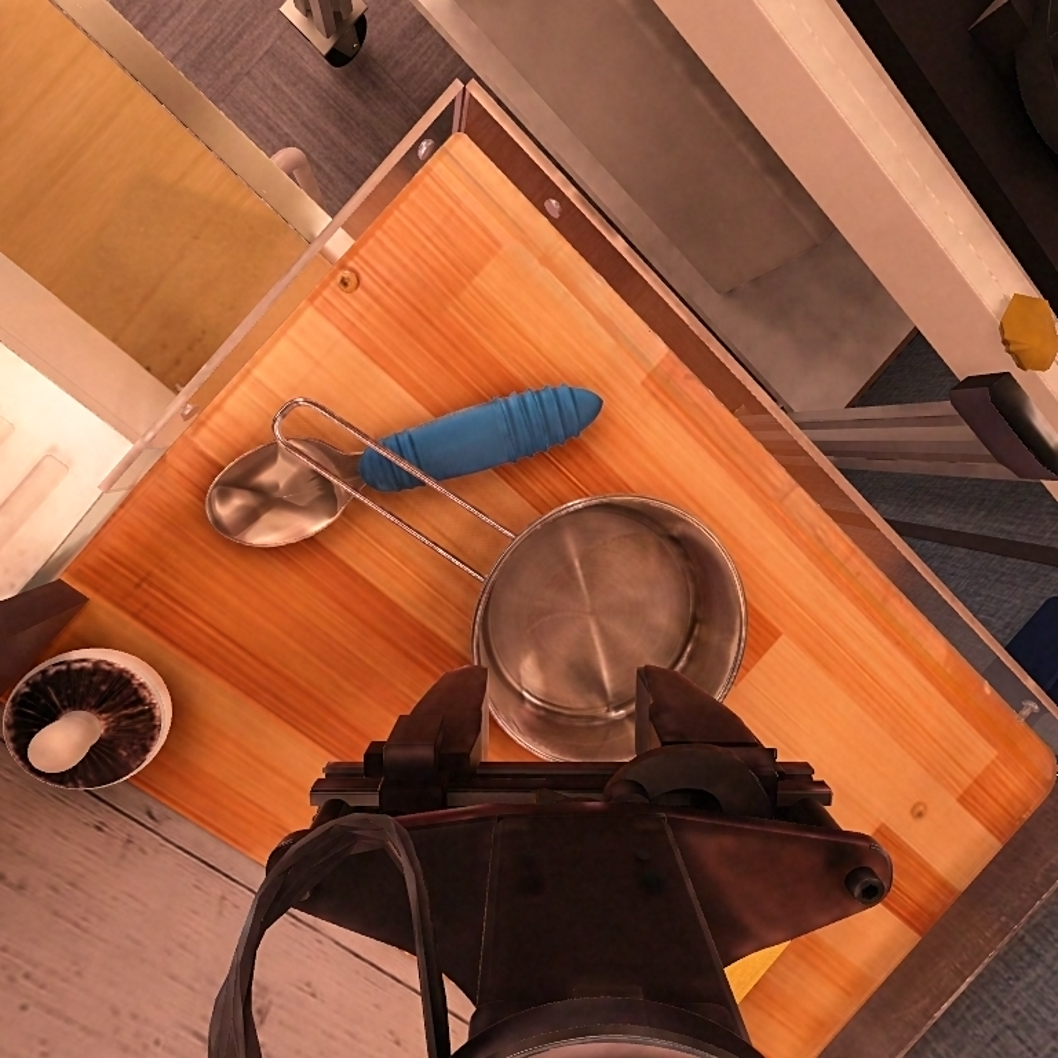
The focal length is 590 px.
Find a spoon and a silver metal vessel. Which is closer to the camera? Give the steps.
Spoon: pixel (522, 430), depth ≈ 20.3 cm
Silver metal vessel: pixel (677, 605), depth ≈ 23.8 cm
Depths: 20.3 < 23.8
Closer to the camera: spoon
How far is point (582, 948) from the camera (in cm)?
6.9
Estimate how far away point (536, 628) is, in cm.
22.9
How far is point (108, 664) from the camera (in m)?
0.185
